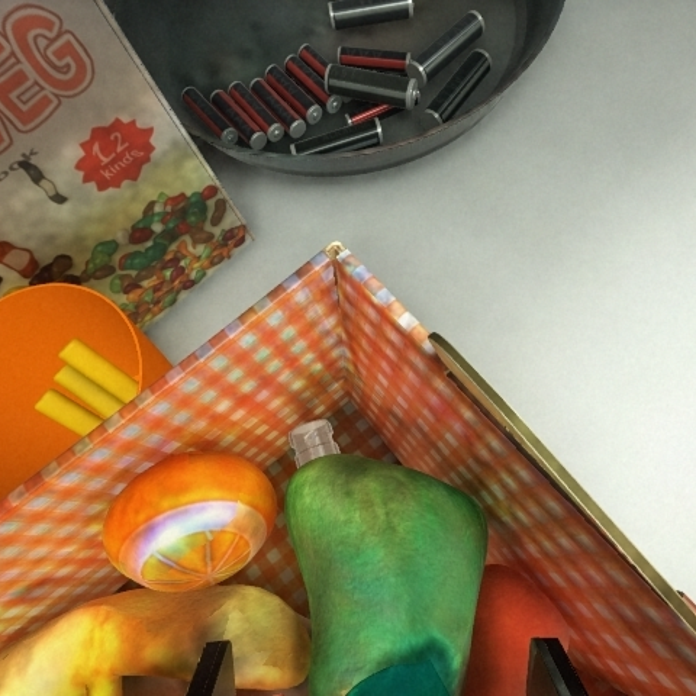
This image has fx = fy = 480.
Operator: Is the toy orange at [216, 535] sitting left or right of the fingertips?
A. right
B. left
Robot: B
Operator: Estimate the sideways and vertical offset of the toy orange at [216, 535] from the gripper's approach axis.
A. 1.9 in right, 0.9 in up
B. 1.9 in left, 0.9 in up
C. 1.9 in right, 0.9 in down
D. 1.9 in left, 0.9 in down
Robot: B
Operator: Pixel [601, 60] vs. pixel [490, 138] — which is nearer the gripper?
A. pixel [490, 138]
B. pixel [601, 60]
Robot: A
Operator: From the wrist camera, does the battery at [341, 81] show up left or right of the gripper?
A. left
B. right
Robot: A
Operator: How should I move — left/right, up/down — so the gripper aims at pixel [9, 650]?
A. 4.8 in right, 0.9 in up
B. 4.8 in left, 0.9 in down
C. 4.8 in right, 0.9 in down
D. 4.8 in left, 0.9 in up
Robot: B
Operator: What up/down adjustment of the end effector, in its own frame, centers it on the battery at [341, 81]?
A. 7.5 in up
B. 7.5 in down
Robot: A
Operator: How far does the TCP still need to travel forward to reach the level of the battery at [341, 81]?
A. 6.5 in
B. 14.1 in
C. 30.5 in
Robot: A
